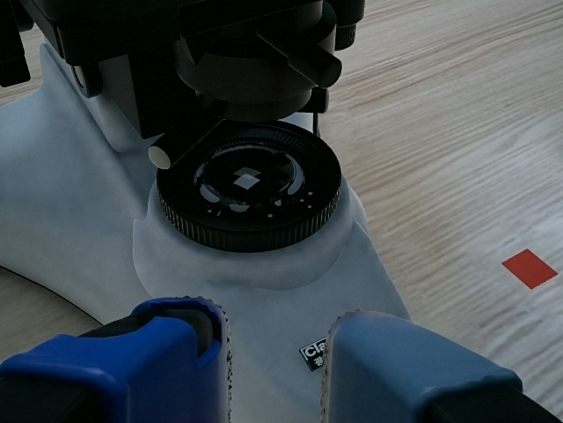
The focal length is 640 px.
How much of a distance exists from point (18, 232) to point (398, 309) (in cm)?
17.0

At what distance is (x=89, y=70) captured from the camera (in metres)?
0.24

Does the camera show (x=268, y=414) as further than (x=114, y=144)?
No

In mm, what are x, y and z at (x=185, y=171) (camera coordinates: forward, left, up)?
(230, 34, 14)

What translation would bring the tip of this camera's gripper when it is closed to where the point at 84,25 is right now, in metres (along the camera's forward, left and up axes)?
(0.018, 0.028, 0.046)

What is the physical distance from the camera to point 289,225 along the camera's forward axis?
20.7cm

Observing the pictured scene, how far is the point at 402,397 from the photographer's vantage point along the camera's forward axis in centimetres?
5.0

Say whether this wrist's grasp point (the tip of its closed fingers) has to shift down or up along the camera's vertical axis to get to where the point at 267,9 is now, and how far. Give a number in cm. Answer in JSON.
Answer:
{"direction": "up", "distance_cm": 5.5}

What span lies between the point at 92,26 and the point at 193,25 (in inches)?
0.74

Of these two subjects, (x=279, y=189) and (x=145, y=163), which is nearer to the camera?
(x=279, y=189)

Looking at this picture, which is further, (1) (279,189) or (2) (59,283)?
(2) (59,283)

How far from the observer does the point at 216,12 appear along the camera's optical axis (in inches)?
4.58

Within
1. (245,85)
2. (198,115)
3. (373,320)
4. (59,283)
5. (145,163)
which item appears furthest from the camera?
(59,283)

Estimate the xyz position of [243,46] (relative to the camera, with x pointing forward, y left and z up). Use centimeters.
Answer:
(17.8, 1.1, 4.5)

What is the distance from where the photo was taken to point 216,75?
18.2 cm

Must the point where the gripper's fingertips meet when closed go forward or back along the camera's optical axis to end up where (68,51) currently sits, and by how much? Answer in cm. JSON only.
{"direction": "forward", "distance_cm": 1.9}

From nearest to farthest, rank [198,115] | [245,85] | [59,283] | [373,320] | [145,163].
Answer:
1. [373,320]
2. [245,85]
3. [198,115]
4. [145,163]
5. [59,283]

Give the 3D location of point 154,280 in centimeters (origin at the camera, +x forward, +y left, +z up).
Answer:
(22.3, 4.4, -2.4)

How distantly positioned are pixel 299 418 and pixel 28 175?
0.17 metres

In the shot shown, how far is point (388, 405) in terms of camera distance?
2.04 inches

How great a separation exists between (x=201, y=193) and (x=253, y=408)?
7.3 cm

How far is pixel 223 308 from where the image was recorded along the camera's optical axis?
0.680 feet

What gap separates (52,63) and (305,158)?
14.5cm

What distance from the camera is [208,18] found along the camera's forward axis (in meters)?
0.12

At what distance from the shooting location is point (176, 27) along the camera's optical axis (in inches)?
4.42

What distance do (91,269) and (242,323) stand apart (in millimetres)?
87

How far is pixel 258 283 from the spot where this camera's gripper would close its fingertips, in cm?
12.6
